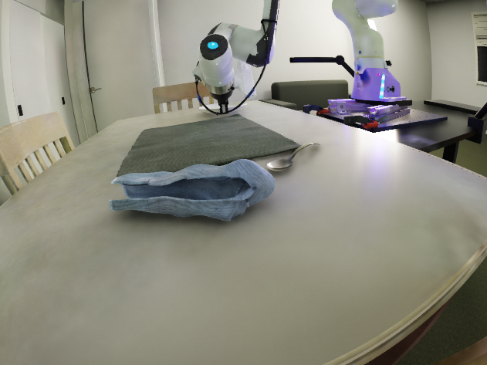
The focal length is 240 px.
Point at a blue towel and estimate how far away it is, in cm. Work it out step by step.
Pixel: (242, 183)
Edges: (188, 166), (194, 215)
Size in pixels = √((194 - 188)² + (215 - 166)²) = 49 px
Physical size ≈ 4.9 cm
Distance = focal length × physical size / size in pixels = 240 × 4.9 / 49 = 24.0 cm
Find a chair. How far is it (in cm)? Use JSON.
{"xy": [5, 155], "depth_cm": 33.4}
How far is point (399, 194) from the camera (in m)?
0.220
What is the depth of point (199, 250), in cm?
18.4
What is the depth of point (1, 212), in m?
0.239
